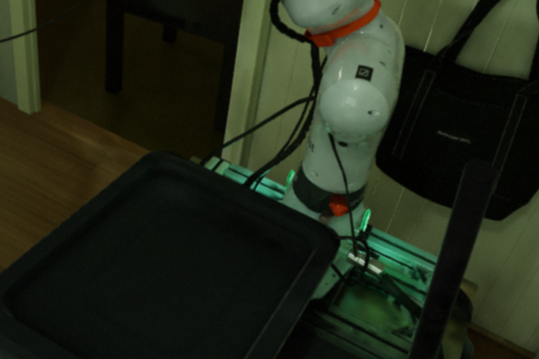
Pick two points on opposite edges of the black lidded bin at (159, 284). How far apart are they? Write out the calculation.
Real size ≈ 34.4 cm
Edge pixels: (59, 224), (277, 355)
Size in the image = sqrt((277 - 59)^2 + (355 - 224)^2) = 254 px
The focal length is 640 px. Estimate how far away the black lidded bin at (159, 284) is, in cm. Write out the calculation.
Distance = focal length * real size / size in the image = 640 * 34.4 / 254 = 86.7 cm
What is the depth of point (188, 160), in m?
1.025
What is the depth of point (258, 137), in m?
2.007
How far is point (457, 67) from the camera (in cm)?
159.5
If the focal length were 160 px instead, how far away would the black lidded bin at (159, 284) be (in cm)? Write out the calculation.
Distance = focal length * real size / size in the image = 160 * 34.4 / 254 = 21.7 cm
